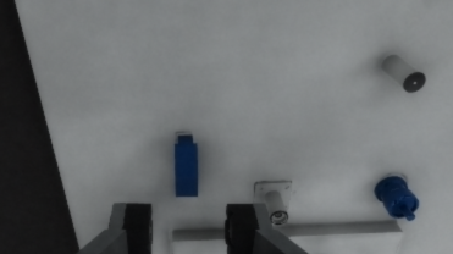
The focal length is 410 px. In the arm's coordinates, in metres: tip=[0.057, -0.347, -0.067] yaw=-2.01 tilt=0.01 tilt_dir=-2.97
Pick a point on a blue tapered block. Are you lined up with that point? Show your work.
Blue tapered block: pixel (186, 147)
Going straight down, the gripper lands at: (187, 191)
Offset right in the picture ~ -0.001 m
Offset up in the picture ~ 0.018 m
Picture right, in the arm's axes = (cos(yaw), sin(yaw)) = (cos(-2.01), sin(-2.01)) = (-0.425, -0.905)
Picture up, in the arm's axes = (-sin(yaw), cos(yaw)) = (0.905, -0.425)
Move = offset right * picture right + offset up * picture up = -0.001 * (-0.425, -0.905) + 0.018 * (0.905, -0.425) = (0.017, -0.007) m
New position = tip + move = (0.057, -0.347) + (0.017, -0.007) = (0.074, -0.354) m
Length of the move = sqrt(0.017**2 + (-0.007)**2) = 0.018 m
Lined up (within 0.02 m)? 0.018 < 0.02, so yes
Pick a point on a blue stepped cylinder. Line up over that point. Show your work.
Blue stepped cylinder: pixel (390, 187)
Going straight down, the gripper lands at: (187, 191)
Offset right in the picture ~ 0.095 m
Offset up in the picture ~ -0.007 m
Picture right, in the arm's axes = (cos(yaw), sin(yaw)) = (cos(-2.01), sin(-2.01)) = (-0.425, -0.905)
Picture up, in the arm's axes = (-sin(yaw), cos(yaw)) = (0.905, -0.425)
Move = offset right * picture right + offset up * picture up = 0.095 * (-0.425, -0.905) + (-0.007) * (0.905, -0.425) = (-0.047, -0.083) m
New position = tip + move = (0.057, -0.347) + (-0.047, -0.083) = (0.010, -0.430) m
Length of the move = sqrt((-0.047)**2 + (-0.083)**2) = 0.095 m
Lined up to begin with (within 0.02 m)? 0.095 >= 0.02, so no
